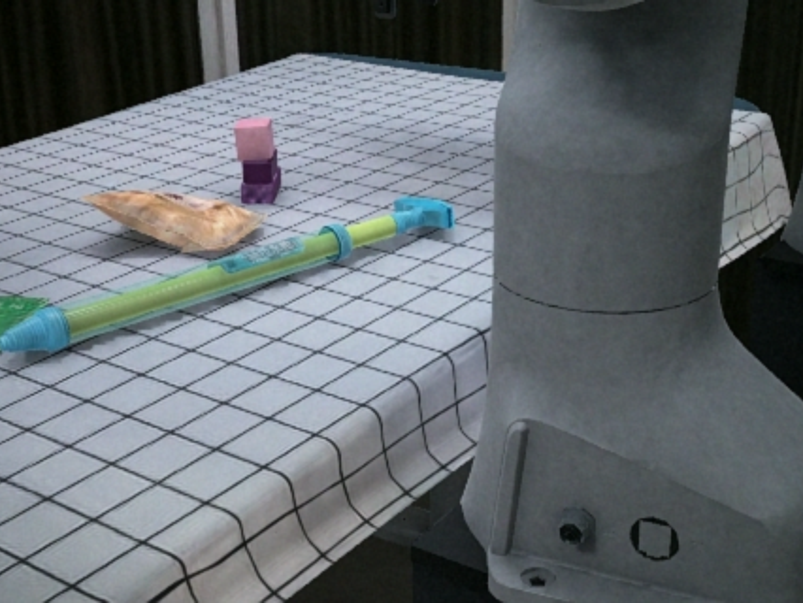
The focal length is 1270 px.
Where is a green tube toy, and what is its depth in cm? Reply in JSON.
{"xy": [191, 283], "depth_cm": 95.4}
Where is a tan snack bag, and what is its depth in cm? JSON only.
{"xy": [164, 221], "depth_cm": 107.6}
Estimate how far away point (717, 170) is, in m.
0.578
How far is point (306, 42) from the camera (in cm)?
189.4
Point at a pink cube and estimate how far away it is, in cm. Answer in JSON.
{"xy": [261, 136], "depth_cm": 119.6}
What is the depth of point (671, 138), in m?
0.558
